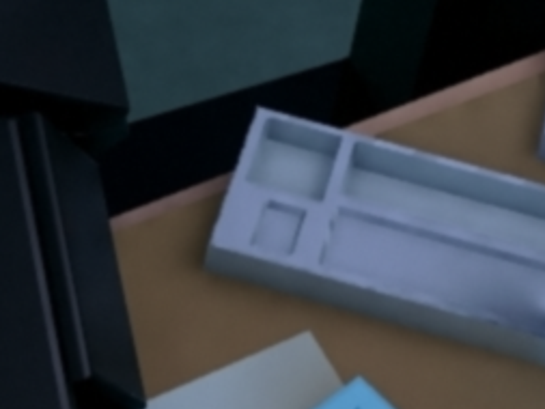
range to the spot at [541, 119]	992 mm
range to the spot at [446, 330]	887 mm
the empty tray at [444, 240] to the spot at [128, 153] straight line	715 mm
